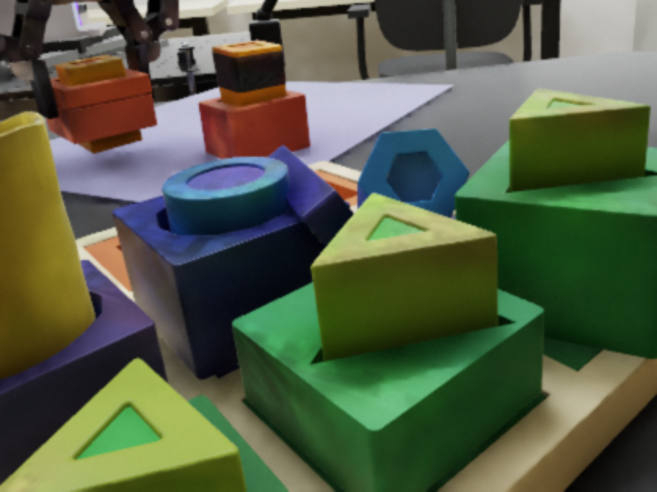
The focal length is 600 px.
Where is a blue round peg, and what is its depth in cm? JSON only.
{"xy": [239, 179], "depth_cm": 18.2}
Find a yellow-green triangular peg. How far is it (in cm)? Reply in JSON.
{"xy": [604, 133], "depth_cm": 16.4}
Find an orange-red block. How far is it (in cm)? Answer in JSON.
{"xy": [80, 124], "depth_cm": 38.3}
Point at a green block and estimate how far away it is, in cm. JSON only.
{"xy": [425, 411], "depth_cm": 11.7}
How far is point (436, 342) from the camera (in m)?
0.132
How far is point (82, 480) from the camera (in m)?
0.095
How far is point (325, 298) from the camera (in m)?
0.126
